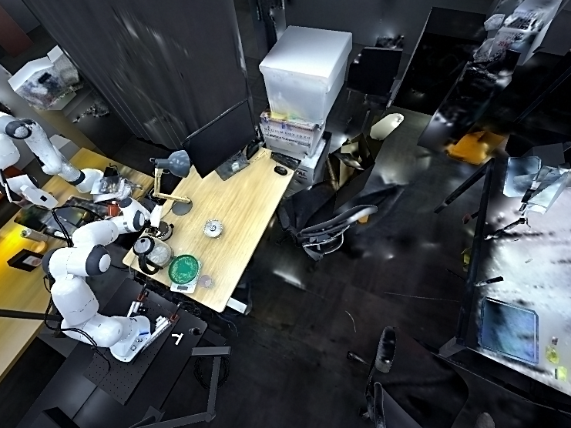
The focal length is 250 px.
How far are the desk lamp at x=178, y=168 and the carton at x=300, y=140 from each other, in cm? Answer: 98 centimetres
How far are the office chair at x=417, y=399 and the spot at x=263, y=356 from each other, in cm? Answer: 111 centimetres
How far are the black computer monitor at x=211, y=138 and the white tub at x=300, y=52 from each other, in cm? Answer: 77 centimetres
